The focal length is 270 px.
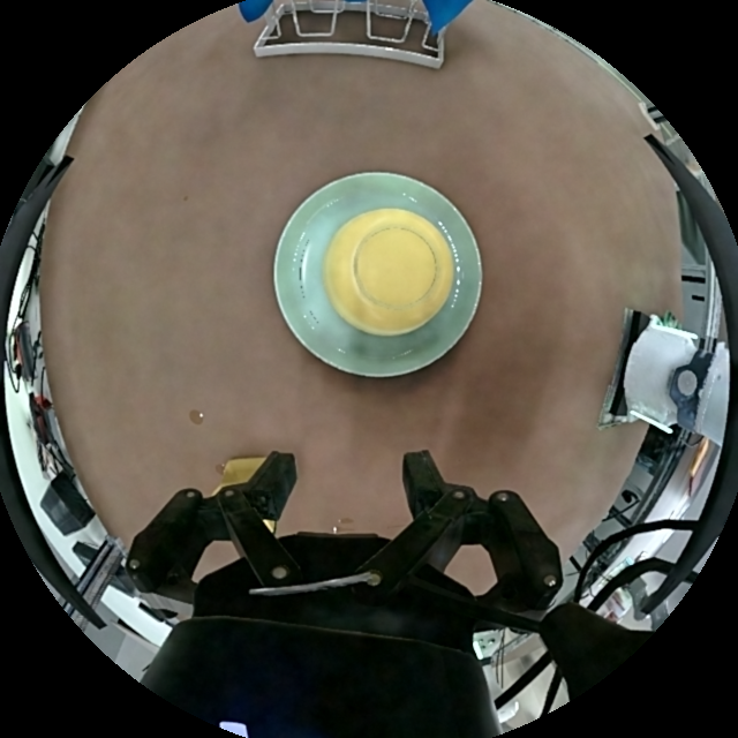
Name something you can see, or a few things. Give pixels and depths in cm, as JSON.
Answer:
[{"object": "plate", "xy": [378, 194], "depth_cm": 21.1}, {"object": "small yellow dish", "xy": [400, 262], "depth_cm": 18.9}]

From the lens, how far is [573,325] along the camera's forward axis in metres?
0.269

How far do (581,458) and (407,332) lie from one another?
38.4cm

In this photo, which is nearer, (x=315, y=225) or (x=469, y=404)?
(x=315, y=225)

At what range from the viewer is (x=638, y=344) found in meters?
0.259

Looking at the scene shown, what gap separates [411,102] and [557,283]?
0.267 m

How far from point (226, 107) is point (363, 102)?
0.508 ft

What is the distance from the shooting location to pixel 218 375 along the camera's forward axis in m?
0.249

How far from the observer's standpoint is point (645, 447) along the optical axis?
2.383 feet

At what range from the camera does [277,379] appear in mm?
256

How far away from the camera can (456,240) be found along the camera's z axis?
0.226 meters

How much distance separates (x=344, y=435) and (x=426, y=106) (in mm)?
378

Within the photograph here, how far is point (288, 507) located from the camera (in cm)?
30.3

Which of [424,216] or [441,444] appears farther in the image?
[441,444]

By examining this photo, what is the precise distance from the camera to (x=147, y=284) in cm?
21.3

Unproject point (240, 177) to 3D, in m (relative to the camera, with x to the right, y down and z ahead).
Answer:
(-0.127, -0.190, 0.196)

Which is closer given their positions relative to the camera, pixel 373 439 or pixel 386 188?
pixel 386 188

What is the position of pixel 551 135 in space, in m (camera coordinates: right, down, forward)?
(0.241, -0.308, 0.196)
